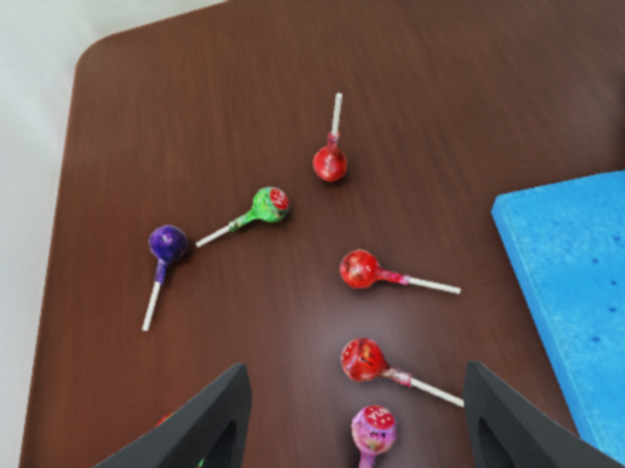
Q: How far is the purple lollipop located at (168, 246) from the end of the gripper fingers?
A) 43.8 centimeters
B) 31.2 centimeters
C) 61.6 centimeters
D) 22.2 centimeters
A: D
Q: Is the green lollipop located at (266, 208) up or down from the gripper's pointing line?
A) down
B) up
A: A
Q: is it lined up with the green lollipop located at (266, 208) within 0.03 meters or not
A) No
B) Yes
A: A
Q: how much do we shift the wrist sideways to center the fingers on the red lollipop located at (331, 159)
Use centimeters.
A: Left 1.9 centimeters.
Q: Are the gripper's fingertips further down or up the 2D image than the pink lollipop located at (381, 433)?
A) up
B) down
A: A
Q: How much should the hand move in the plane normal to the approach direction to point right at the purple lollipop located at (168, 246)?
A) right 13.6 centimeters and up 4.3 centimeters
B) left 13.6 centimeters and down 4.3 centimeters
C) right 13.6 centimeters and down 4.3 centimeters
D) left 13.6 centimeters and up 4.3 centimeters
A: B
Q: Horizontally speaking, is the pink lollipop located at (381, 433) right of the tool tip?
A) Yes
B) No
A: A
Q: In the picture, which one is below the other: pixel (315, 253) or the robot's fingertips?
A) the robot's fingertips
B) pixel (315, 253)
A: A
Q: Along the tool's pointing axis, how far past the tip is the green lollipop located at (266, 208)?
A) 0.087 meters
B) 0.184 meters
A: B
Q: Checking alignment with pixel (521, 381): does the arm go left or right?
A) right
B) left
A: A
